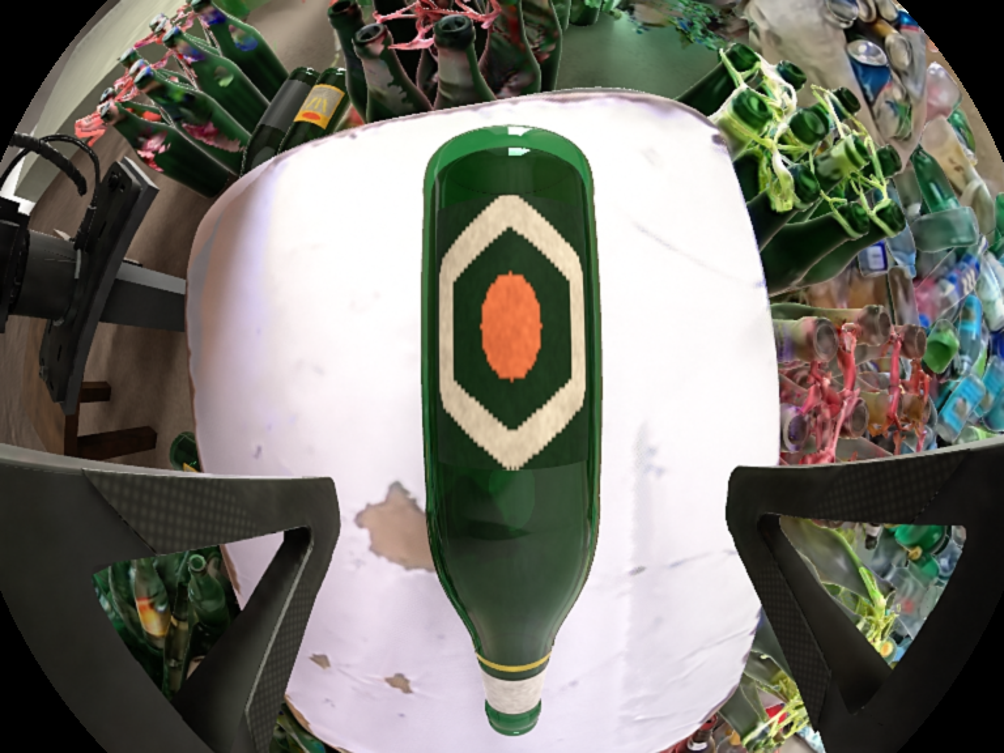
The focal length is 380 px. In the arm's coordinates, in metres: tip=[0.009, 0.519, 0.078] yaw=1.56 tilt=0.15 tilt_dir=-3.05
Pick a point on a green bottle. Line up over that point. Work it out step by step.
Green bottle: pixel (540, 379)
Going straight down, the gripper lands at: (533, 473)
Offset right in the image: about 0.002 m
Offset up in the image: about 0.027 m
Image right, in the arm's axes = (cos(yaw), sin(yaw)) = (cos(1.56), sin(1.56)) = (0.011, 1.000)
Image up, in the arm's axes = (-sin(yaw), cos(yaw)) = (-1.000, 0.011)
Move = offset right * image right + offset up * image up = 0.002 * (0.011, 1.000) + 0.027 * (-1.000, 0.011) = (-0.027, 0.002) m
Target = tip + move = (0.009, 0.519) + (-0.027, 0.002) = (-0.018, 0.521) m
Length of the move = sqrt((-0.027)^2 + 0.002^2) = 0.027 m
Lined up before the move (within 0.02 m)? 0.027 >= 0.02, so no
